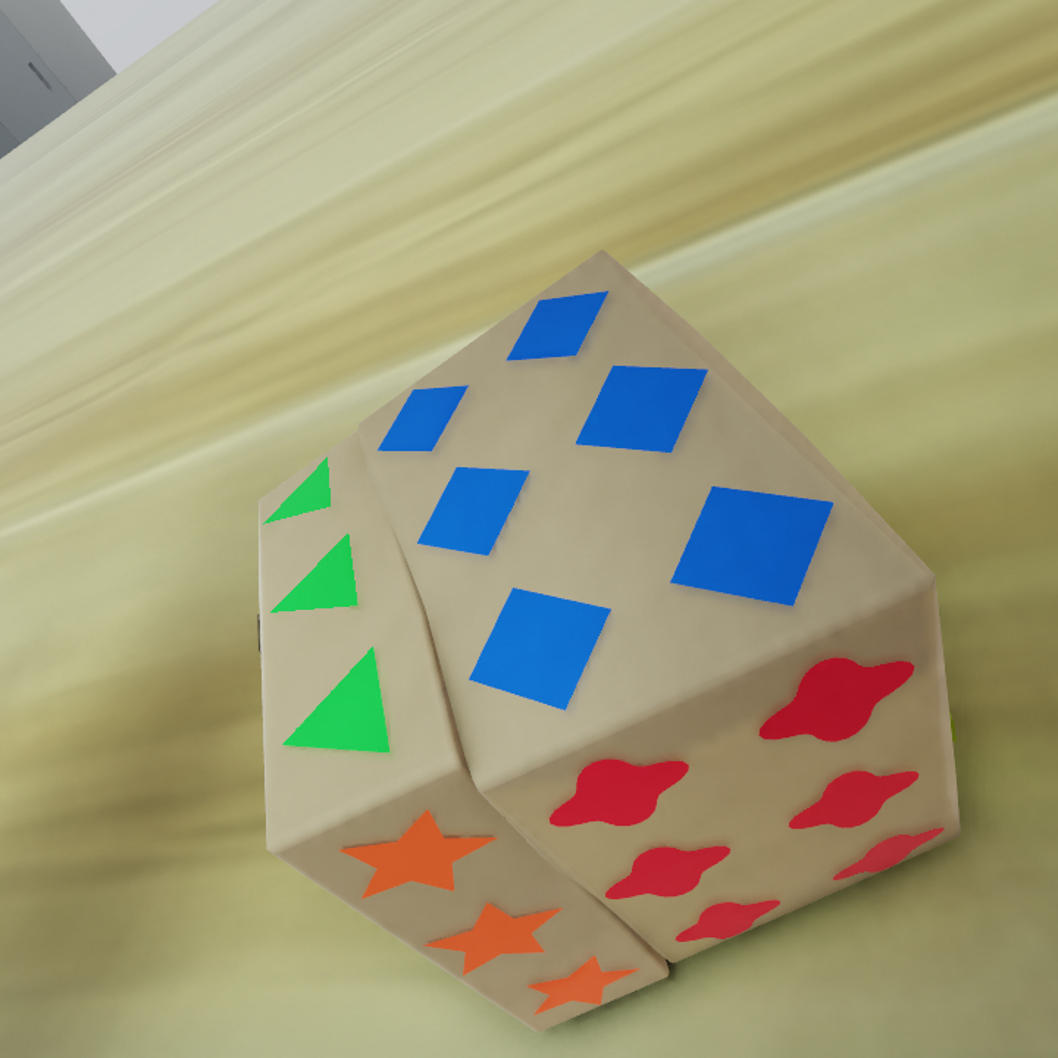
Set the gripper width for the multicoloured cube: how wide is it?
about 2 inches

